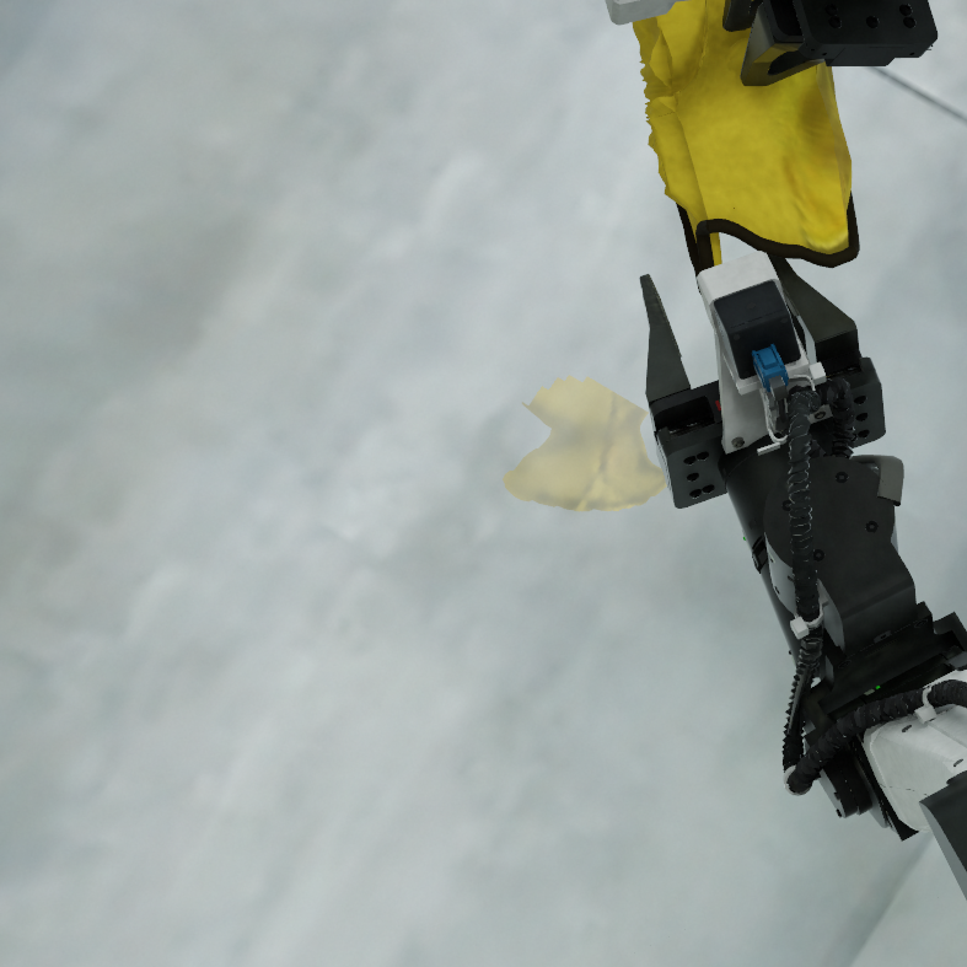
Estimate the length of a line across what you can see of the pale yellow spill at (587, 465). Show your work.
Physical size ≈ 6.5 cm
Edges: (578, 511), (604, 387)
Size in the image = sqrt((604 - 578)^2 + (511 - 387)^2) = 127 px
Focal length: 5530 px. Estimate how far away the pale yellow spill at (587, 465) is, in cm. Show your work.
Distance = focal length * physical size / size in the image = 5530 * 6.5 / 127 = 283.0 cm
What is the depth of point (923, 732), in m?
2.328
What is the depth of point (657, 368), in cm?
247.3
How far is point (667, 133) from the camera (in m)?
2.484
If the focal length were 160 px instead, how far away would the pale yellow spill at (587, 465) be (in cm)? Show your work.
Distance = focal length * physical size / size in the image = 160 * 6.5 / 127 = 8.2 cm
